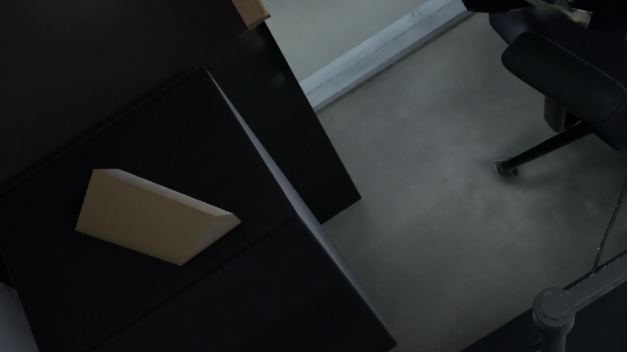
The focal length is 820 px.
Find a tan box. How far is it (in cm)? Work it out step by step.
Location: (128, 208)
Edges: (85, 195), (217, 239)
Size in the image = √((217 - 85)² + (239 - 195)²) = 139 px
Physical size ≈ 20.9 cm
Depth = focal length · physical size / size in the image = 820 · 20.9 / 139 = 123.3 cm
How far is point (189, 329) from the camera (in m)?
1.34
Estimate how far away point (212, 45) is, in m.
1.46
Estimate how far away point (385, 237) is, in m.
2.21
